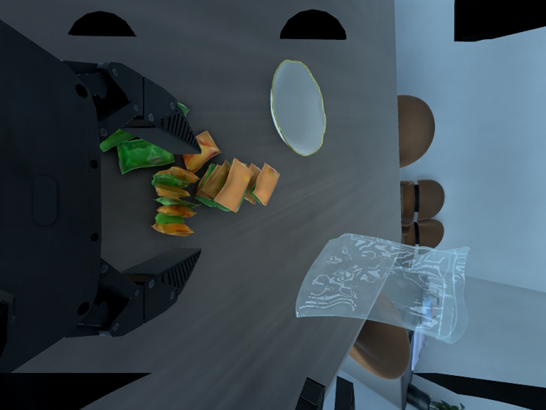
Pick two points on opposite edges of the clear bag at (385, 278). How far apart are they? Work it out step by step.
True span ≈ 14.1 cm
Endpoints: (381, 322), (390, 240)
Apparent span = √((390 - 381)² + (322 - 240)²) = 82 px
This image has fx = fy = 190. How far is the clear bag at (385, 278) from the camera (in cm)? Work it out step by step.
Distance from the camera = focal length · true span / apparent span = 190 · 14.1 / 82 = 32.7 cm
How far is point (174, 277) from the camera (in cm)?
14.0
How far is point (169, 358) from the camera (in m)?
0.22
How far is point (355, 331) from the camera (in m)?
0.63
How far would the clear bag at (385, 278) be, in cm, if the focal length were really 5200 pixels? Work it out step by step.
Distance from the camera = focal length · true span / apparent span = 5200 · 14.1 / 82 = 894.1 cm
